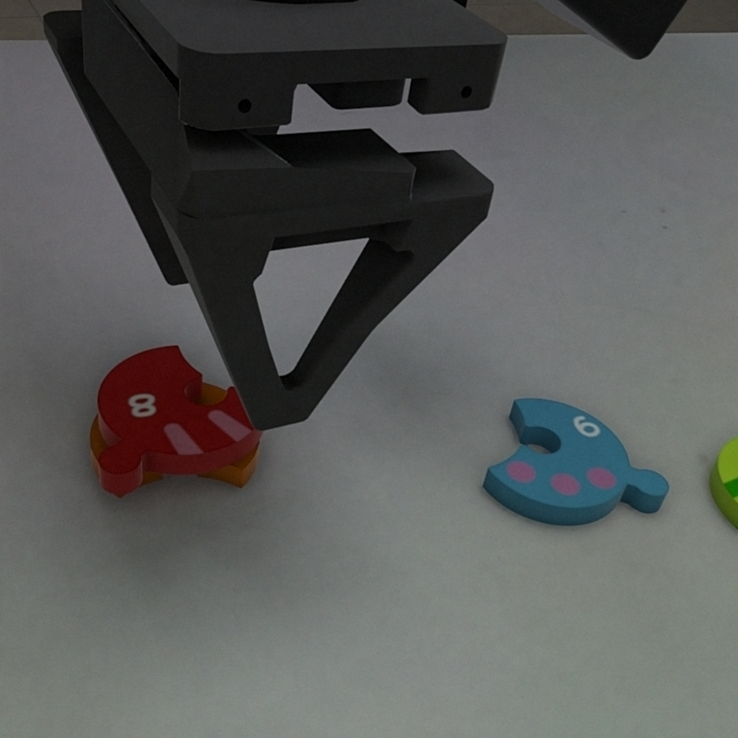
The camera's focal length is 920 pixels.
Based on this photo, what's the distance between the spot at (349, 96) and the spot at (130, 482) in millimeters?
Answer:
Roughly 117 millimetres
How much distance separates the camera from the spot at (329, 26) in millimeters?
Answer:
Roughly 166 millimetres
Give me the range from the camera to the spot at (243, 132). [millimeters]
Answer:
Roughly 170 millimetres
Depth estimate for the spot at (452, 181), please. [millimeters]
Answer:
Roughly 190 millimetres
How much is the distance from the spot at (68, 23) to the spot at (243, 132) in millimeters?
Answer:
Roughly 88 millimetres
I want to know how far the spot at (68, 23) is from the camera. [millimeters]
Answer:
Roughly 228 millimetres
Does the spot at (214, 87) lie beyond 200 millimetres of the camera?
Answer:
No
